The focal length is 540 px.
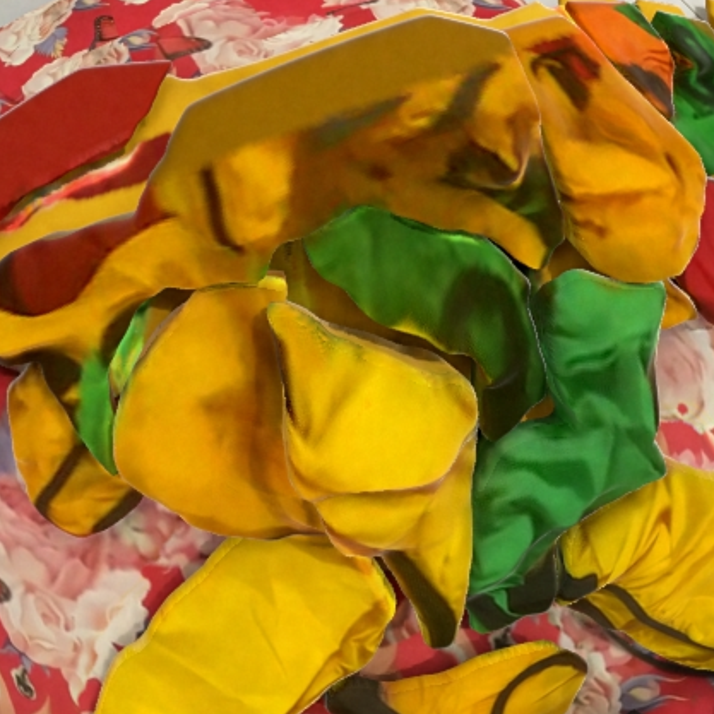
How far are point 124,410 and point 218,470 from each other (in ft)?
0.22

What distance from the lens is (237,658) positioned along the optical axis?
12.98 inches

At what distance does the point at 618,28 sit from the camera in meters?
0.48

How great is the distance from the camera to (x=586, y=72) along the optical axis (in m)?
0.38

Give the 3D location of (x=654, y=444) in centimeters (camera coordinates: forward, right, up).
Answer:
(32.8, 20.2, -6.4)

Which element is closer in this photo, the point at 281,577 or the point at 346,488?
the point at 346,488

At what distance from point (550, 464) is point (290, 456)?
180mm

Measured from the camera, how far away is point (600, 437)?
0.33 meters

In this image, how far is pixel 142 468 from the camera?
293 millimetres

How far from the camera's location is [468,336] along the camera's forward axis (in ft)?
1.09

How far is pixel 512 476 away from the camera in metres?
0.34

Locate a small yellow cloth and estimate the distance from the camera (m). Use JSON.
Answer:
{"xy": [425, 706], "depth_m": 0.331}

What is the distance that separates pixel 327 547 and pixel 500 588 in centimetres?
12.8

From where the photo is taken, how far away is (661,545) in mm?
341

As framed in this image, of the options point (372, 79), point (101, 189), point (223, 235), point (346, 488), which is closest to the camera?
point (346, 488)

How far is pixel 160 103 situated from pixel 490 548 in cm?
45.3

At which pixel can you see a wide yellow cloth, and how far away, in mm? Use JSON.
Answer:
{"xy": [692, 538], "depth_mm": 336}

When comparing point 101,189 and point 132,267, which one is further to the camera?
point 101,189

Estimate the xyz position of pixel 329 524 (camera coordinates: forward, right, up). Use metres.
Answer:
(0.280, -0.016, -0.090)
